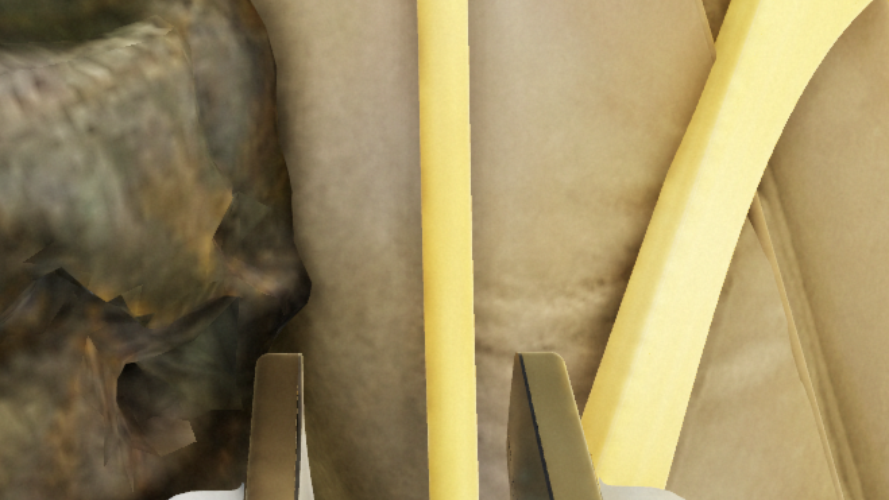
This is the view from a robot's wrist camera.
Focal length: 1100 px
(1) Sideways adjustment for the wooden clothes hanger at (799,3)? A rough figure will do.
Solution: That's 0.09m to the right.
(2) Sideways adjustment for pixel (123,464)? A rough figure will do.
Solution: That's 0.05m to the left.
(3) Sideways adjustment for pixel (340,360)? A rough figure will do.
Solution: That's 0.01m to the left.
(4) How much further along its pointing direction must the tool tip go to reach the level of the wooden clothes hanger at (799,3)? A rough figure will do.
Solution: Close to 0.10m.
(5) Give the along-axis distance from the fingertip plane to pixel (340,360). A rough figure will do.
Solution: Approx. 0.06m.
